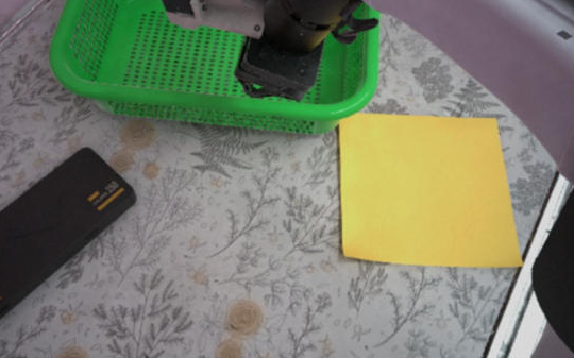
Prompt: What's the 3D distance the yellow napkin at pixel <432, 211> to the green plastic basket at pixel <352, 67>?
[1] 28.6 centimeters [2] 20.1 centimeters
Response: [2]

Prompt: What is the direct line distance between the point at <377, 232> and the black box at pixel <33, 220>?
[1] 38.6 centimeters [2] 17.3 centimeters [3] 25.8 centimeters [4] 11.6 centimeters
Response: [1]

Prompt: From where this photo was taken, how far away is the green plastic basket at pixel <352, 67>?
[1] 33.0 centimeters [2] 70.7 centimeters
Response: [2]

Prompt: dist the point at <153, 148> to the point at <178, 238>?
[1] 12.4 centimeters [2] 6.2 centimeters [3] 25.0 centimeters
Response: [1]

